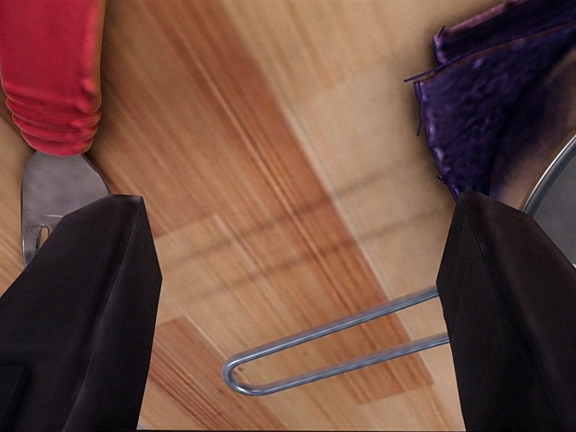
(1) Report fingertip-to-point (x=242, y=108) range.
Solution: 4.7 centimeters.
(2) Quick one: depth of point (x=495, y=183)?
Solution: 13.3 centimeters.
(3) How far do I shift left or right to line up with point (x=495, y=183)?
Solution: Right 4.7 centimeters.
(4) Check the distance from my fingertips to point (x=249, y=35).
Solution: 5.0 centimeters.
